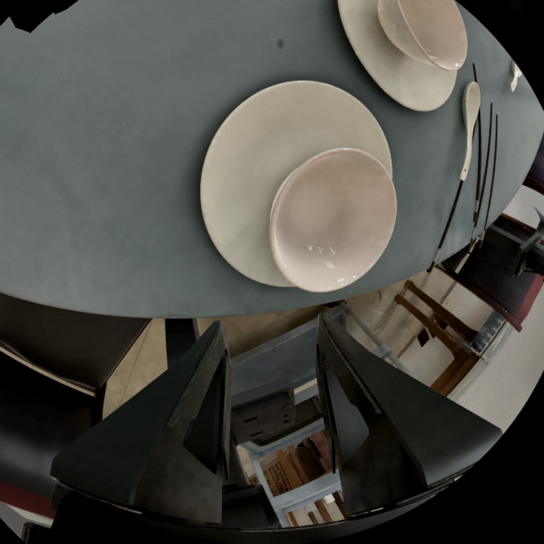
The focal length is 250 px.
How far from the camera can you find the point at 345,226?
8.74 inches

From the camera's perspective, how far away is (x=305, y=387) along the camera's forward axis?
6.052ft

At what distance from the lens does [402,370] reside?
0.91 m

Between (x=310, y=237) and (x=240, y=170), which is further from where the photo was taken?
(x=310, y=237)

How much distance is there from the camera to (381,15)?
122 mm

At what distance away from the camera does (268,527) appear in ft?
0.36

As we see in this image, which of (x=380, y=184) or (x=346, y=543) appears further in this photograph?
(x=380, y=184)

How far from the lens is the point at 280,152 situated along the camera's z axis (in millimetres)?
186

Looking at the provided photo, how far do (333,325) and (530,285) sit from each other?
1322mm

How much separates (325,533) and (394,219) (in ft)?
0.69

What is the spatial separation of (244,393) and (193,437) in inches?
6.04

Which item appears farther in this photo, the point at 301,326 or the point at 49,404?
the point at 301,326

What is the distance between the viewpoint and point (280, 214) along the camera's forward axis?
0.648 feet

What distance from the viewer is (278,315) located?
52.67 inches

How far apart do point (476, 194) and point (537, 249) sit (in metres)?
0.33

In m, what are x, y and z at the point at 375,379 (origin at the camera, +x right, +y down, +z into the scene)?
(0.025, 0.026, 0.054)

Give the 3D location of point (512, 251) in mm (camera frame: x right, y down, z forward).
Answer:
(637, -54, 452)

